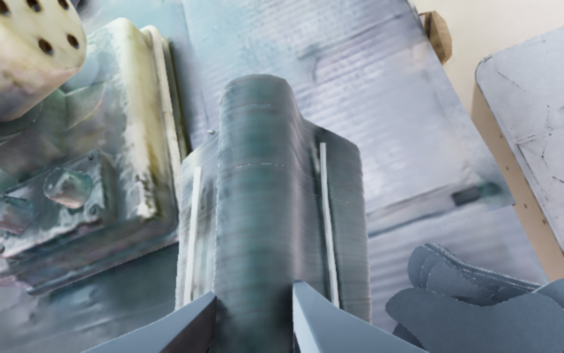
What's the distance to the spot at pixel x=266, y=62 from the camera position? Give it in centimetres.
Answer: 36.3
which one is more distant the spot at pixel x=530, y=126 or the spot at pixel x=396, y=131
Answer: spot at pixel x=530, y=126
How far away does the spot at pixel x=143, y=337 sit from the point where this was shot? Give it in centimetres.
Answer: 6.8
